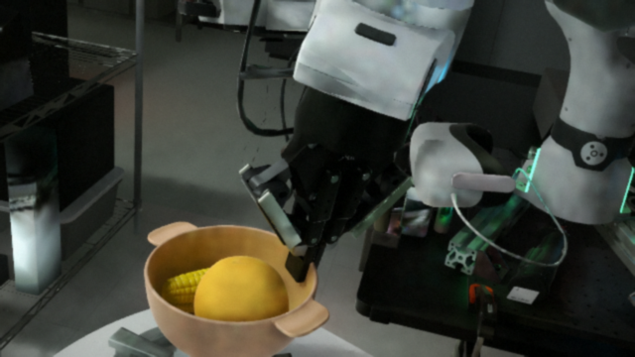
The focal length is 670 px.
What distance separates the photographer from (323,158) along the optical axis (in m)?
0.423

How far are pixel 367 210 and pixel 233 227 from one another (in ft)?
0.352

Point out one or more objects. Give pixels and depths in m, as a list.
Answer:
- headset (471, 168): 0.911 m

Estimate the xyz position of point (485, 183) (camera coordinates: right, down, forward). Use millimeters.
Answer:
(226, 7, 902)

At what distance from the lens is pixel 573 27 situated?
37.84 inches

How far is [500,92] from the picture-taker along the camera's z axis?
1.814 meters

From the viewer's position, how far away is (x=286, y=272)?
1.680 ft

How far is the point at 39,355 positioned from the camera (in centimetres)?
173.7

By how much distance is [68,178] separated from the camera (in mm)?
1838

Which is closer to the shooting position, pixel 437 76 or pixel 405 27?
pixel 405 27

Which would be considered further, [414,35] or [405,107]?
[414,35]

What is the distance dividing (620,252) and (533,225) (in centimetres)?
13.5

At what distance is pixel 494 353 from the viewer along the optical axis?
1.985 meters

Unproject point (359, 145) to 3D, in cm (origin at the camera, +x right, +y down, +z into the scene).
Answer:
(2.5, -2.0, 40.2)

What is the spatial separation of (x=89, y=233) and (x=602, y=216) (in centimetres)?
150.3

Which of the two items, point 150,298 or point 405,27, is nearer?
point 405,27

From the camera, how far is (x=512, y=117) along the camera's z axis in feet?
5.359

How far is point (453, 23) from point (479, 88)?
151.1cm
